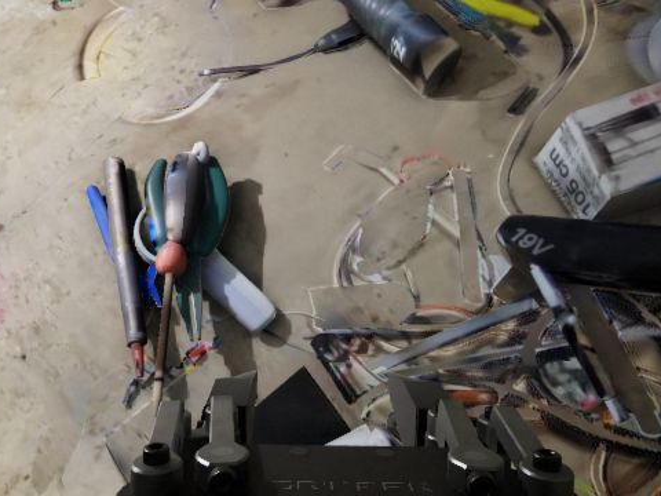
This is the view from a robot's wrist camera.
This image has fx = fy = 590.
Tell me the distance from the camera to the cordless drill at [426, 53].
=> about 512 millimetres
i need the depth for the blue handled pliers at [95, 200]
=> about 477 millimetres
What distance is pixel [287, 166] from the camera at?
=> about 517 millimetres
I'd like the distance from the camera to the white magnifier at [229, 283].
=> about 457 millimetres
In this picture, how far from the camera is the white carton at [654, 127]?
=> about 468 millimetres
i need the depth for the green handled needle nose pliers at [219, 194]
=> about 466 millimetres
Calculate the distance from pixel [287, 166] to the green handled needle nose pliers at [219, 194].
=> about 78 millimetres
